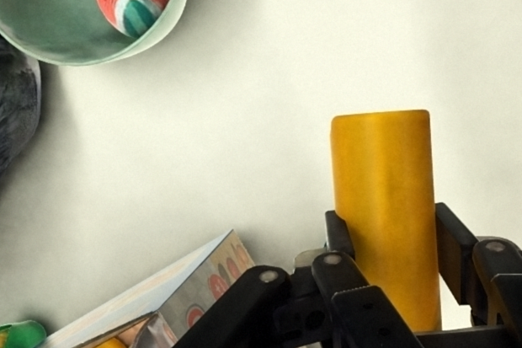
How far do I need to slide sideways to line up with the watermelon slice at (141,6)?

139 mm to the left

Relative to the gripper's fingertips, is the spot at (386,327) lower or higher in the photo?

lower

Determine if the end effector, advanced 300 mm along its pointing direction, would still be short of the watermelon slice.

no

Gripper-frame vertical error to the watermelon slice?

92 mm up

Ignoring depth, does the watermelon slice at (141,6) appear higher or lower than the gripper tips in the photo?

higher

